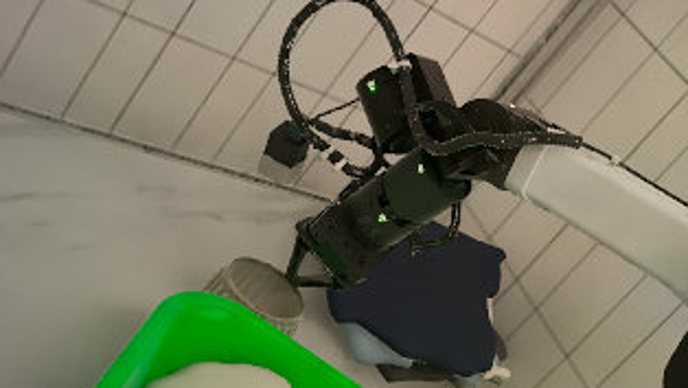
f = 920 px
- Pixel (x=215, y=33) is how far from the camera (cm)? Tell me briefly.
- About 106.5 cm from the camera.
- Camera distance of pixel (x=562, y=338) (cm)? Tell me briefly.
- The depth is 113.7 cm.
- Of pixel (x=237, y=321) and pixel (x=362, y=119), which has the smaller depth? Tell me briefly.
- Pixel (x=237, y=321) is nearer the lens.
- Is it pixel (x=29, y=318) or pixel (x=640, y=117) that's farther from the camera? Tell me briefly.
- My answer is pixel (x=640, y=117).
